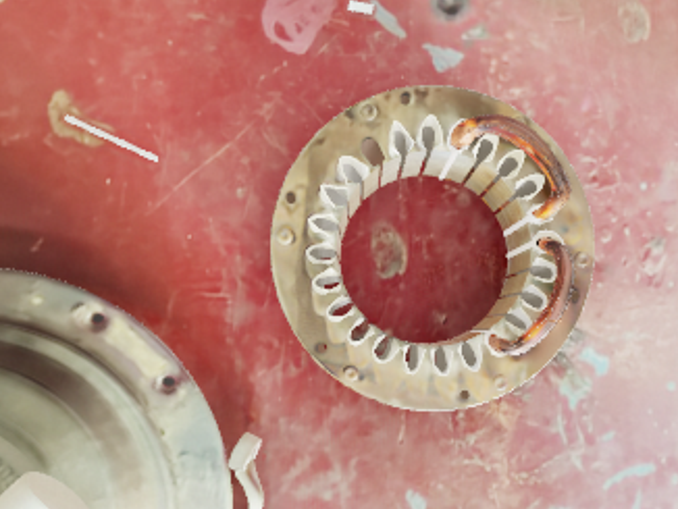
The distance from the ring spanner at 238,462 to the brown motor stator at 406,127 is 168 mm.
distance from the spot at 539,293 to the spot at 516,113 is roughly 81 mm
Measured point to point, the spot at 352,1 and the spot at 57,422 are 251 mm apart.
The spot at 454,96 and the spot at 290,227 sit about 93 mm from each other.
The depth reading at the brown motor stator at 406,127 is 240 mm.
